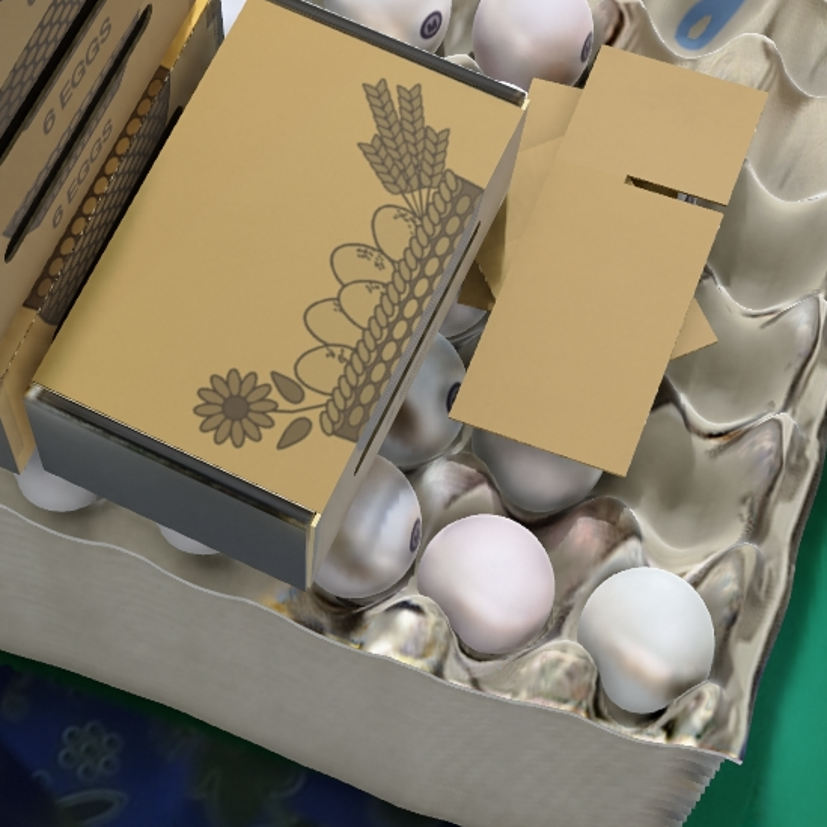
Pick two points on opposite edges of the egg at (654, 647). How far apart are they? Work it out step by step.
True span ≈ 4.0 cm
Edges: (613, 575), (681, 694)
Span in pixels = √((681 − 613)² + (694 − 575)²) = 137 px
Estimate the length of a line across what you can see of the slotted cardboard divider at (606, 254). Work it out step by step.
True span ≈ 5.7 cm
Edges: (527, 224), (695, 288)
Span in pixels = √((695 − 527)² + (288 − 224)²) = 180 px
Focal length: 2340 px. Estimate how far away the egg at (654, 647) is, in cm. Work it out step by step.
Distance from the camera = focal length × true span / span in pixels = 2340 × 4.0 / 137 = 68.3 cm
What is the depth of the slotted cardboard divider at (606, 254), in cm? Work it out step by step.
Distance from the camera = focal length × true span / span in pixels = 2340 × 5.7 / 180 = 74.1 cm
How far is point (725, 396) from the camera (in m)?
0.786
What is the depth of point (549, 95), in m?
0.771
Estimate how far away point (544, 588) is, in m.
0.714
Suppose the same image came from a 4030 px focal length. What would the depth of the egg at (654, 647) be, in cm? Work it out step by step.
Distance from the camera = focal length × true span / span in pixels = 4030 × 4.0 / 137 = 117.7 cm
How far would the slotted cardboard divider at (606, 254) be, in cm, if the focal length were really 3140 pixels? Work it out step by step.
Distance from the camera = focal length × true span / span in pixels = 3140 × 5.7 / 180 = 99.4 cm
